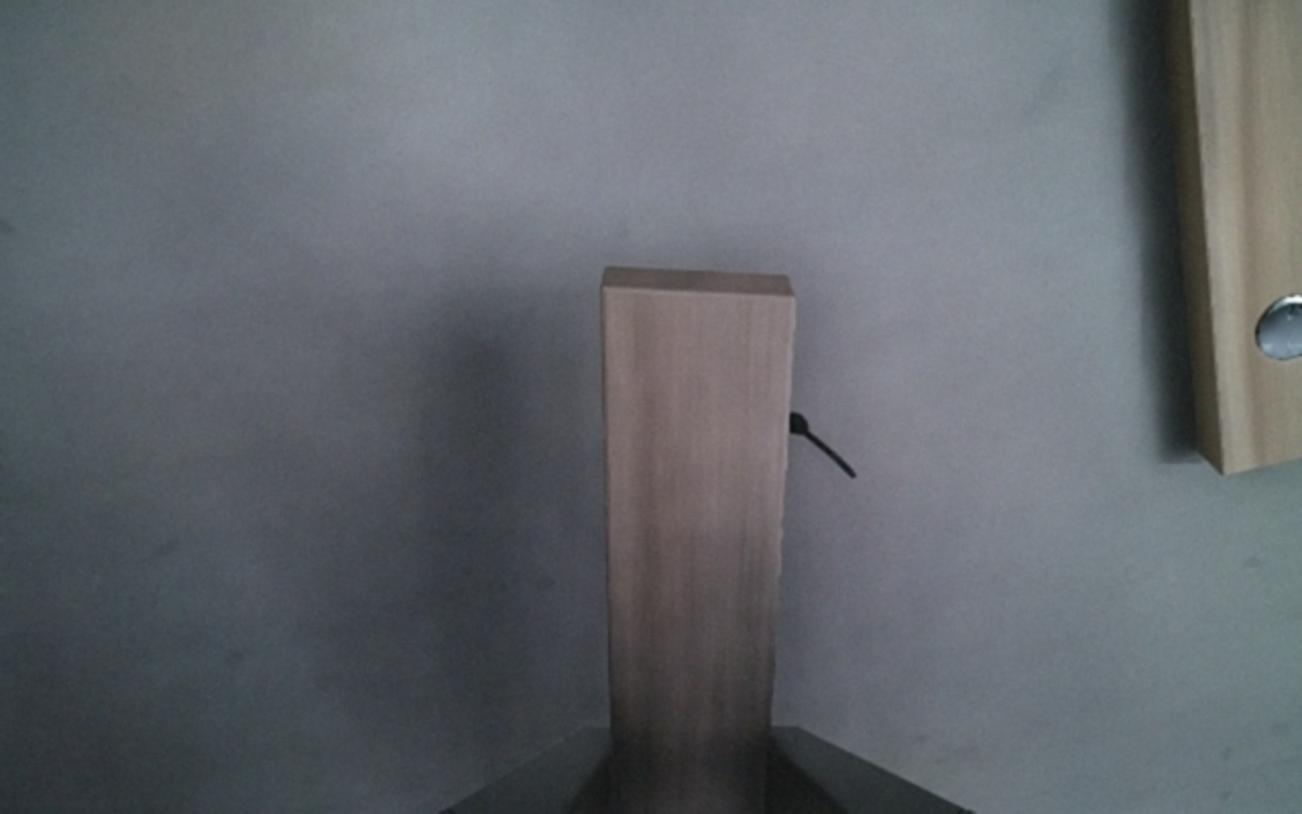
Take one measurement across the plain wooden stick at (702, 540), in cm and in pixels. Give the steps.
Physical span ≈ 1.7 cm
Opposite edges: (606, 540), (780, 540)
Span in the image = 780 - 606 = 174 px
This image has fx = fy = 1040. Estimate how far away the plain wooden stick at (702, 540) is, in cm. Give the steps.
Distance = focal length * physical span / span in the image = 1040 * 1.7 / 174 = 10.2 cm
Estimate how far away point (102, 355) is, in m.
0.13
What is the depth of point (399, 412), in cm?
13.4
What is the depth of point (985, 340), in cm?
12.9
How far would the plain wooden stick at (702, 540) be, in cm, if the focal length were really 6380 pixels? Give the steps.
Distance = focal length * physical span / span in the image = 6380 * 1.7 / 174 = 62.3 cm
